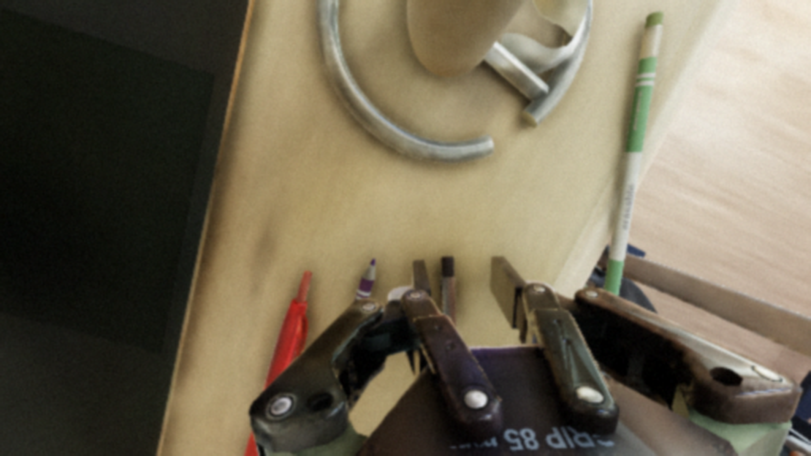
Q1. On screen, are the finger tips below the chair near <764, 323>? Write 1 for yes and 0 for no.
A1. 0.

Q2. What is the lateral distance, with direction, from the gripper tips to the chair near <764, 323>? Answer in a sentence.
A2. Lining my fingers up with the chair near <764, 323> takes a sideways move of 29.2 centimeters to the right.

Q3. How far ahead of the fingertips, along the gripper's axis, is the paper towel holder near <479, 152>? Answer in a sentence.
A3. Along the tool axis, the paper towel holder near <479, 152> sits beyond the tool tip by 0.8 centimeters.

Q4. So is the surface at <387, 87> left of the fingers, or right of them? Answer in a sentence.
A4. The surface at <387, 87> is positioned to the gripper's left.

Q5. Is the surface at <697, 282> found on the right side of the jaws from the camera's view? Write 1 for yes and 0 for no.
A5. 1

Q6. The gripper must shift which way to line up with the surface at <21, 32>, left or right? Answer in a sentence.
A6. Horizontally, the surface at <21, 32> is offset from the gripper to the left.

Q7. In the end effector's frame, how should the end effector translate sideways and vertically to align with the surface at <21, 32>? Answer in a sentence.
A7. In the tool frame, pointing the fingers straight at the surface at <21, 32> calls for a shift of 21.0 centimeters to the left and 11.9 centimeters up.

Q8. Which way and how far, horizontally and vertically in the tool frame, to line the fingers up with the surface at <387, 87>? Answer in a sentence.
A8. To center the surface at <387, 87> on the tool axis, the gripper moves 3.9 centimeters to the left and 9.7 centimeters up.

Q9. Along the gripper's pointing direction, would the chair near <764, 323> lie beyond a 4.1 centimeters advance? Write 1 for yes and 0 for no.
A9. 1

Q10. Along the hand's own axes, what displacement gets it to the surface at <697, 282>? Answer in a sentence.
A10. The TCP reaches the surface at <697, 282> after a tool-frame translation of 28.8 centimeters to the right, 8.0 centimeters down and 14.2 centimeters forward.

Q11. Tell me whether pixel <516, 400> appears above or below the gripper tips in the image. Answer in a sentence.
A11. In the image, pixel <516, 400> is below the gripper tips.

